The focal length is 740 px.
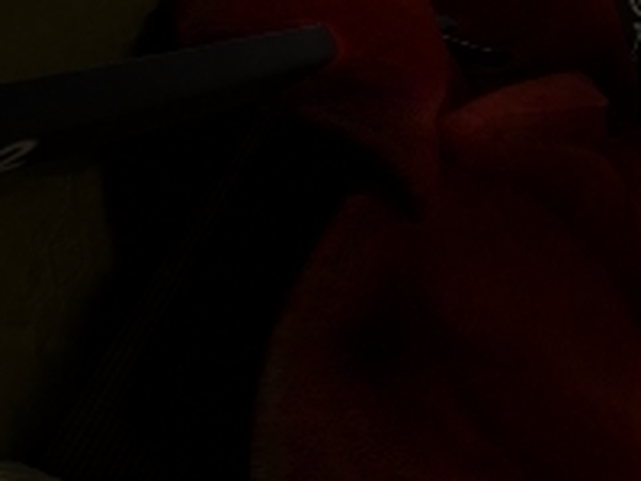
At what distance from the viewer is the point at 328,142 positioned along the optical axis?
0.47 m

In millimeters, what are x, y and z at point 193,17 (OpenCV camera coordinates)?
(-57, -103, 336)

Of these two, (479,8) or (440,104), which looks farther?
(479,8)

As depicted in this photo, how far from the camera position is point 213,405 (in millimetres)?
420

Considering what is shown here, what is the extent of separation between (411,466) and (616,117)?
0.26 meters

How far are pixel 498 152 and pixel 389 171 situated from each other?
5.7cm

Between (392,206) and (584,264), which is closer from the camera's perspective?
(392,206)

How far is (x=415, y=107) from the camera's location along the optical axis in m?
0.30

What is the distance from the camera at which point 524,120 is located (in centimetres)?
32.1

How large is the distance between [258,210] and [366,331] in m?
0.17

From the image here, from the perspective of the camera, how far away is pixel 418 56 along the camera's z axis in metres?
0.33

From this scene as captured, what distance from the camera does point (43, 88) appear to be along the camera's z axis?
220 millimetres

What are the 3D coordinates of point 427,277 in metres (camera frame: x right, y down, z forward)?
(0.046, 0.015, 0.310)

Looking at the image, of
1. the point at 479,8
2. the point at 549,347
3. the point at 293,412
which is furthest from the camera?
the point at 479,8

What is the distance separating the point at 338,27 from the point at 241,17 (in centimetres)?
4.5

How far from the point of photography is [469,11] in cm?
39.6

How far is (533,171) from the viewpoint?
329 mm
